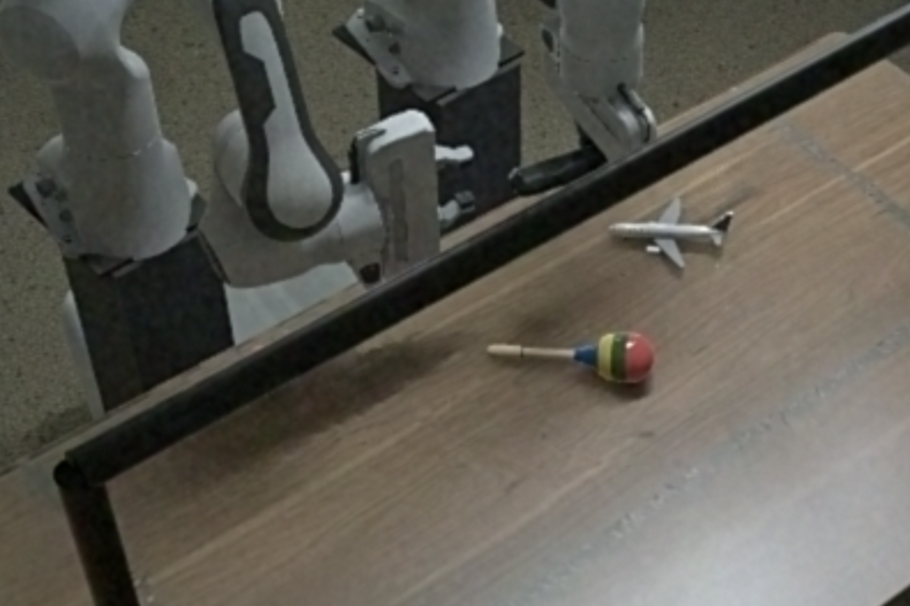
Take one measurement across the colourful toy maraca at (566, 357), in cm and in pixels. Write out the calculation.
Actual size ≈ 19.4 cm
Edges: (488, 357), (653, 357)
Size in the image = 653 - 488 = 165 px
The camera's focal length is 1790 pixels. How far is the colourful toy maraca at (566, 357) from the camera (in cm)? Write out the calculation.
Distance = focal length · actual size / size in the image = 1790 · 19.4 / 165 = 210.5 cm
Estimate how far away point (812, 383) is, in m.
2.07
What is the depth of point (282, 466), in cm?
195.5
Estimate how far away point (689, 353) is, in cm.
208.9
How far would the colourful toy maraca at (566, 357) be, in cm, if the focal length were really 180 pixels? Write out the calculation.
Distance = focal length · actual size / size in the image = 180 · 19.4 / 165 = 21.2 cm
